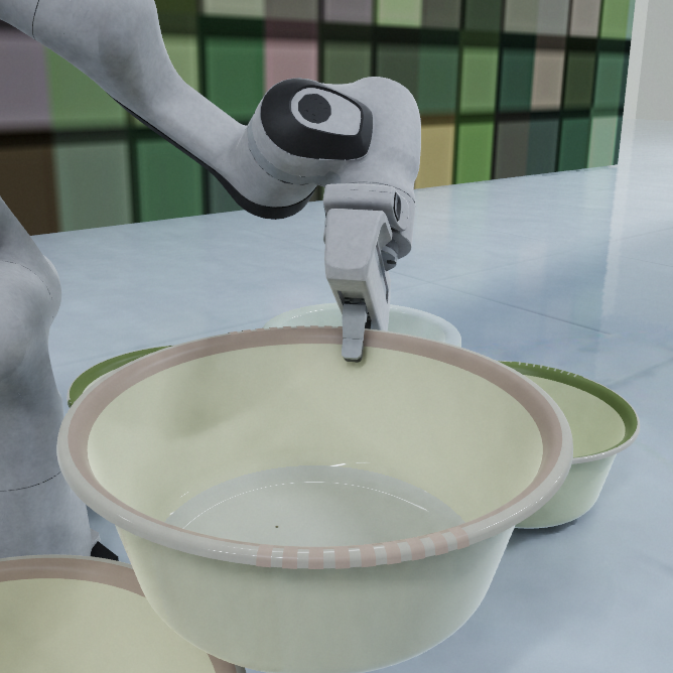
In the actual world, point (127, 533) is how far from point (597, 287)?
around 2.057 metres
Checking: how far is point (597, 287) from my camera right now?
around 2.304 metres
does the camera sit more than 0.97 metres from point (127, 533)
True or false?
false
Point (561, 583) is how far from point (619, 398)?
around 0.324 metres
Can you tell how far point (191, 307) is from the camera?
around 2.045 metres
